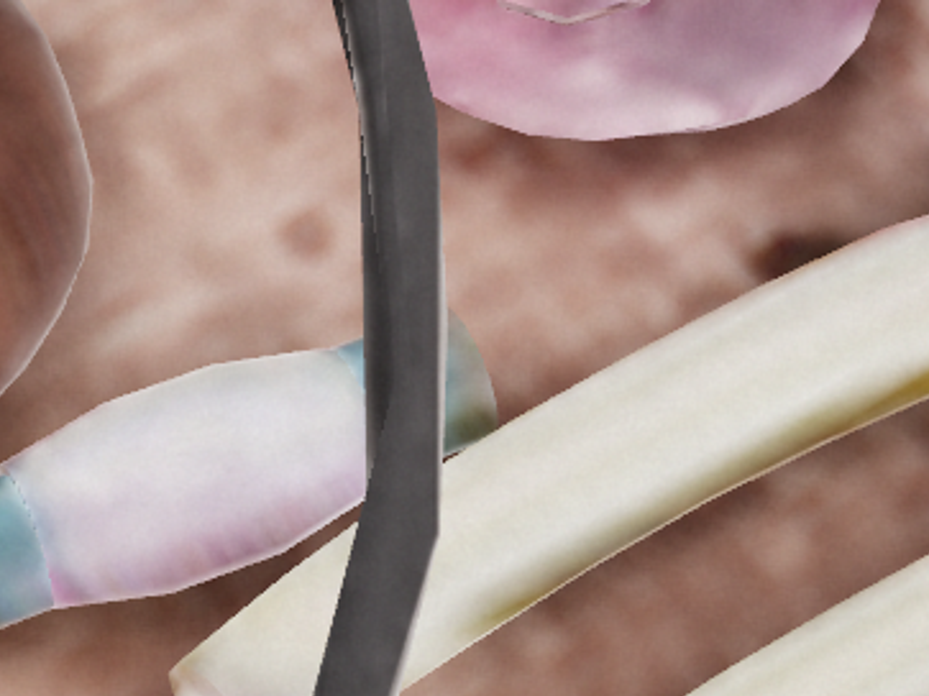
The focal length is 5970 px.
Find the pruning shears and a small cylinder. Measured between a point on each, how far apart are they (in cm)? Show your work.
Pruning shears: pixel (884, 356), depth: about 56.2 cm
Small cylinder: pixel (195, 477), depth: about 54.9 cm
Difference in the image plane: about 6.6 cm
Depth difference = 56.2 - 54.9 = 1.3 cm
Total distance = sqrt(difference in the image plane^2 + depth difference^2) = sqrt(6.6^2 + 1.3^2) = 6.7 cm
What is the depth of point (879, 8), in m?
0.600
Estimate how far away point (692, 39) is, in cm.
57.8
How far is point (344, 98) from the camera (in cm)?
59.3
